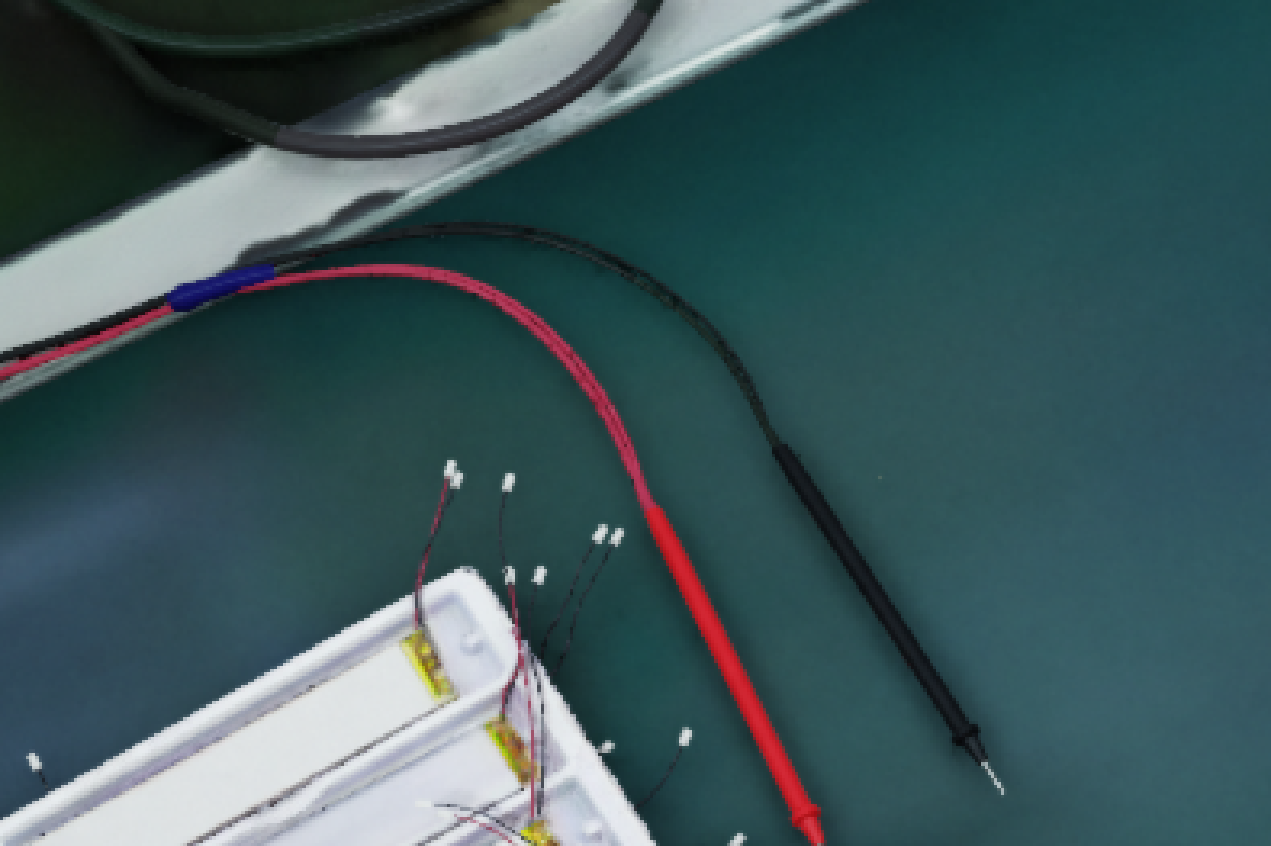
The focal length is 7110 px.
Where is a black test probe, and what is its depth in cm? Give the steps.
Position in the image: (799, 474)
Endpoints: (775, 450), (1003, 789)
Size in pixels = √((1003 − 775)² + (789 − 450)²) = 409 px
Actual size ≈ 12.6 cm
Depth = focal length × actual size / size in pixels = 7110 × 12.6 / 409 = 219.0 cm
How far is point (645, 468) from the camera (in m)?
2.09
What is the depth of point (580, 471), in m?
2.09
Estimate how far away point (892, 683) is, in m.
2.06
